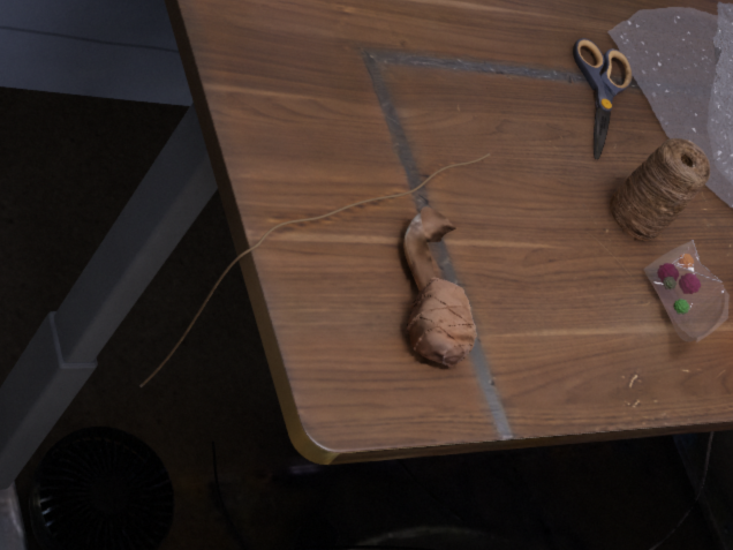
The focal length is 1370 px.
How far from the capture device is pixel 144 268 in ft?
5.01

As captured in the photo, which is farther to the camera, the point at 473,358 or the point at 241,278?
the point at 241,278

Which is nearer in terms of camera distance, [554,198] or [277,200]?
[277,200]

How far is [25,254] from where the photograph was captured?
220.1cm

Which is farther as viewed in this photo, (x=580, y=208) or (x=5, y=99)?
(x=5, y=99)

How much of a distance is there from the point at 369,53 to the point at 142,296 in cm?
90.3

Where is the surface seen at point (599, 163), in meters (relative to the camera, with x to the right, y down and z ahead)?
(0.273, -0.131, 1.595)

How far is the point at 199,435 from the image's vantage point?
2180mm

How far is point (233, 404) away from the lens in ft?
7.36

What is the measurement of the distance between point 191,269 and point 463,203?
100.1 cm

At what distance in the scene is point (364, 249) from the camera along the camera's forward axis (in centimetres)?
132.6

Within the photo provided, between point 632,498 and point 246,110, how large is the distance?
4.887 ft

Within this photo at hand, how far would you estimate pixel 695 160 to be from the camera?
1496mm

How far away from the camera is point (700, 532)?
8.586ft

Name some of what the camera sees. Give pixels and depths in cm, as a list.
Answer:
- floor fan (128, 514): 198.1 cm
- brown twine spool (662, 203): 150.1 cm
- scissors (603, 85): 166.4 cm
- clear plastic packet (686, 277): 148.4 cm

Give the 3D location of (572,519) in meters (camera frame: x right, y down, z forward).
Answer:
(0.369, 0.438, 2.473)

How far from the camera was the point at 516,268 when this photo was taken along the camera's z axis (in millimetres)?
1422

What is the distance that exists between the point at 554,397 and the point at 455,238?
7.50 inches
